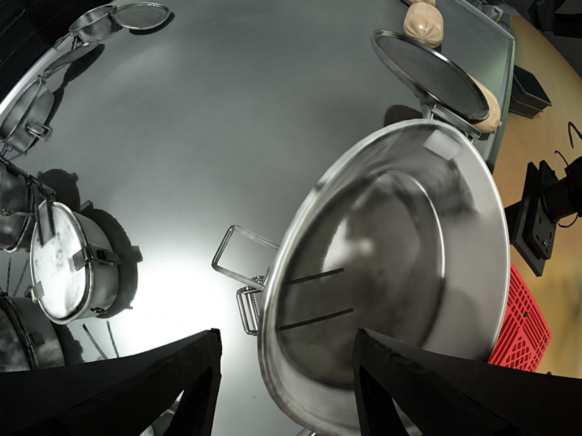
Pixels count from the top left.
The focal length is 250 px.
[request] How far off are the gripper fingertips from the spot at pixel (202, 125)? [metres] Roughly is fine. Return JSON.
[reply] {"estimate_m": 0.33}
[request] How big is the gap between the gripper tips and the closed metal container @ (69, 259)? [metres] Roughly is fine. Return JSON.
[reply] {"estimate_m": 0.28}
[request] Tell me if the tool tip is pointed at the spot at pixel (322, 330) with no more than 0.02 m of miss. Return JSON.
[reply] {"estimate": false}
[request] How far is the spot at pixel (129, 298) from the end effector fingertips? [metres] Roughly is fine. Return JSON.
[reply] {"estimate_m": 0.28}
